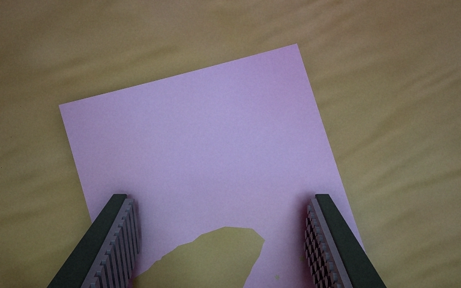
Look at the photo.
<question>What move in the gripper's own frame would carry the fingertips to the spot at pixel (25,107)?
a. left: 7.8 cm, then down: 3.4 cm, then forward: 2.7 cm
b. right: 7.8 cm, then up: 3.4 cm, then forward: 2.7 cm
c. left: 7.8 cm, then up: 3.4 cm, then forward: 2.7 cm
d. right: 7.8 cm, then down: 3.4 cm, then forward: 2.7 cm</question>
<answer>c.</answer>
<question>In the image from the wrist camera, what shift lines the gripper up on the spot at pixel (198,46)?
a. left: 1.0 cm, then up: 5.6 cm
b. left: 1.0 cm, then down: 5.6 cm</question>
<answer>a.</answer>
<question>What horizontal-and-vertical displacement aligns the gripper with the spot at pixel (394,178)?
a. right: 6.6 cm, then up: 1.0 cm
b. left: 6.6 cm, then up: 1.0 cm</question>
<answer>a.</answer>
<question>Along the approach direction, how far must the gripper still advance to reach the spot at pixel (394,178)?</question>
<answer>1.2 cm</answer>
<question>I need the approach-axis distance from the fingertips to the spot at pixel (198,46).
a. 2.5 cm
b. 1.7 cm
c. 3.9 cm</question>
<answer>c.</answer>
